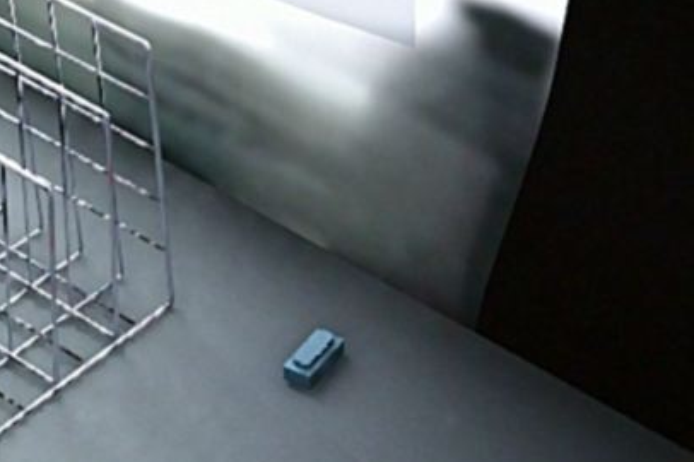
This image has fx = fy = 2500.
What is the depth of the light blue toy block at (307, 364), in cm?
121.0
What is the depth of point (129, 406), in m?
1.168
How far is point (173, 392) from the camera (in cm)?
117.3
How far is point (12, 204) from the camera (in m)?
1.291
